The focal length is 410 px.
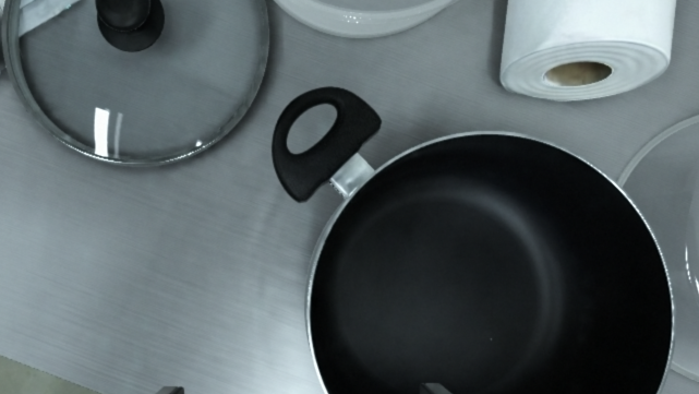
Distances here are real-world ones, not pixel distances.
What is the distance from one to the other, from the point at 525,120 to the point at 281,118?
251 millimetres

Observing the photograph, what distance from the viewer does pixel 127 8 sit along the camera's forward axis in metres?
0.326

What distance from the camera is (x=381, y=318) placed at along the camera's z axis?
0.369 meters

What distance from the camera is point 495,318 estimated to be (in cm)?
38.2

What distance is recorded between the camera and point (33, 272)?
0.337 m

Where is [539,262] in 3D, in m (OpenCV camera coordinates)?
(0.169, 0.063, 0.394)

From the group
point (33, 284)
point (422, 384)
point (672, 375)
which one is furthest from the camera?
point (672, 375)

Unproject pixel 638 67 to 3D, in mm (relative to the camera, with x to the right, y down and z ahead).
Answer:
(212, -93, 352)

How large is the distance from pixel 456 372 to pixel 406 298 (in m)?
0.080

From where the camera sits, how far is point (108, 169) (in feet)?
1.183

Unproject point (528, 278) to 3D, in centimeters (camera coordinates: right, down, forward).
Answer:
(16.0, 7.7, 39.2)

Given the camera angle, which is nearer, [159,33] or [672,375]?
[159,33]

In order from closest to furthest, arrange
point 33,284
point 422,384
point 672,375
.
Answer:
1. point 422,384
2. point 33,284
3. point 672,375

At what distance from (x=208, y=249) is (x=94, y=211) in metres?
0.113

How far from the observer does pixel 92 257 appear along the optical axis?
346mm

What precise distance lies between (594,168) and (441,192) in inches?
4.76

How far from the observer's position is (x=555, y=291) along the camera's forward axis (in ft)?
1.274

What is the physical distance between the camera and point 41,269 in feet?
1.111

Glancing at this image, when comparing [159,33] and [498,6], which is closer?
[159,33]

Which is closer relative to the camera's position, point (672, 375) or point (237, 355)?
point (237, 355)

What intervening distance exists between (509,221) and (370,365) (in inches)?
7.19

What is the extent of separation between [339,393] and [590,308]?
0.726ft

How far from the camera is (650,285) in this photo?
1.021 ft
